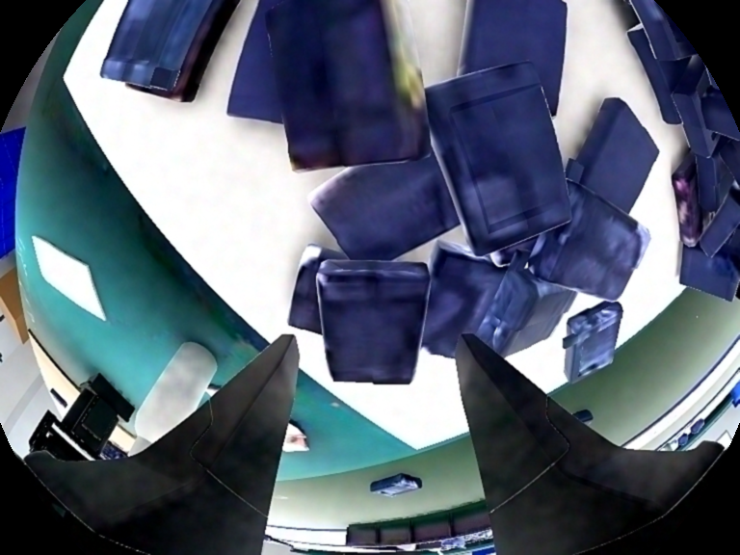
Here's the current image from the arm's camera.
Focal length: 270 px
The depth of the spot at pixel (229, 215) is 0.096 m.
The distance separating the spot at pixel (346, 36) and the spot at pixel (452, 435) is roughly 0.220 m.
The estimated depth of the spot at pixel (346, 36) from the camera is 0.038 m.
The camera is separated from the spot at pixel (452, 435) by 0.172 m.
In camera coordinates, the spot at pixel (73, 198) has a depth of 0.090 m.
